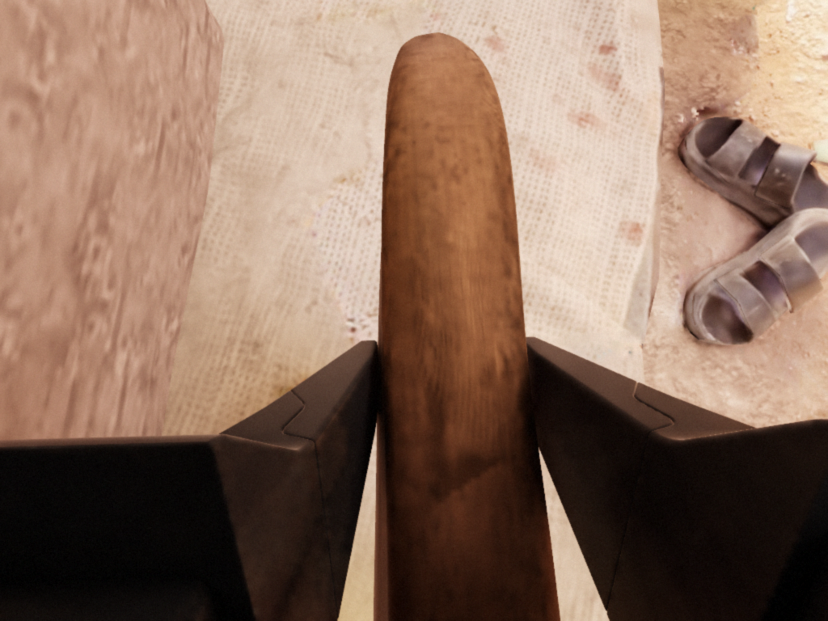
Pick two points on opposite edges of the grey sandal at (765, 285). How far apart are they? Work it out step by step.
Real size ≈ 11.0 cm
Opposite edges: (745, 251), (783, 314)
Apparent size = sqrt((783 - 745)^2 + (314 - 251)^2) = 74 px
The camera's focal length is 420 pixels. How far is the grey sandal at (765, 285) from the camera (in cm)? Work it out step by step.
Distance = focal length * real size / apparent size = 420 * 11.0 / 74 = 62.4 cm
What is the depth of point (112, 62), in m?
0.218
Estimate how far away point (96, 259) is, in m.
0.215
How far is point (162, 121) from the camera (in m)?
0.258
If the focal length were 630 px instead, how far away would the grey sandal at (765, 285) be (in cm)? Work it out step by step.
Distance = focal length * real size / apparent size = 630 * 11.0 / 74 = 93.6 cm
